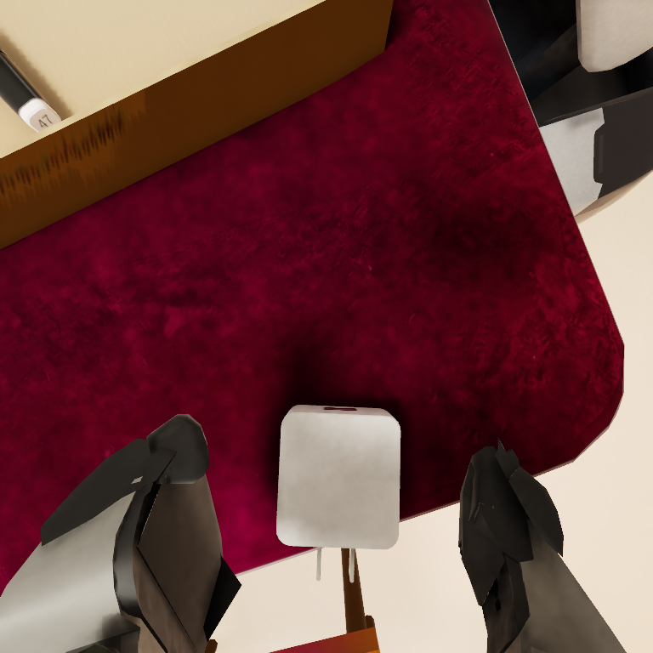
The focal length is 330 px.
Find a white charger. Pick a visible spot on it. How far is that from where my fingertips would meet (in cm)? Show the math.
Where the fingertips would meet: pixel (339, 453), depth ≈ 10.1 cm
White charger: pixel (347, 482), depth ≈ 12.1 cm
Forward = object depth - fingertip depth = 12.1 - 10.1 = 2.0 cm
Right of the fingertips ≈ 0.4 cm
Down from the fingertips ≈ 1.8 cm
Distance = √(forward² + right² + down²) = √(2.0² + 0.4² + 1.8²) = 2.7 cm
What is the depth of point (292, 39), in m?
0.127
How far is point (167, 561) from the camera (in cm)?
6.3
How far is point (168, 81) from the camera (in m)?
0.118
